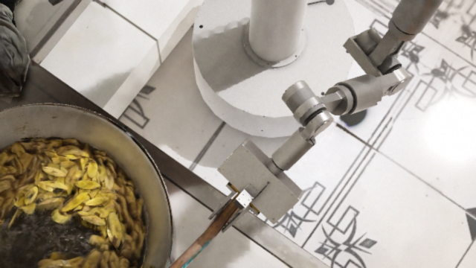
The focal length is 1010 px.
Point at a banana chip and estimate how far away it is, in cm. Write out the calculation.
Position in the image: (90, 217)
Endpoints: (77, 213), (105, 224)
Size in the image = √((105 - 77)² + (224 - 213)²) = 30 px
Physical size ≈ 6.9 cm
Depth = focal length · physical size / size in the image = 1010 · 6.9 / 30 = 232.3 cm
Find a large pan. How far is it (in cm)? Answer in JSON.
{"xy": [149, 181], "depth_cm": 227.8}
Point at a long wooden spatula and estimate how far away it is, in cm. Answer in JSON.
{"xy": [212, 235], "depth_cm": 213.7}
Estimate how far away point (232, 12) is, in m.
3.170
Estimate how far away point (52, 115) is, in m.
2.310
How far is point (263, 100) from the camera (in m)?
3.089
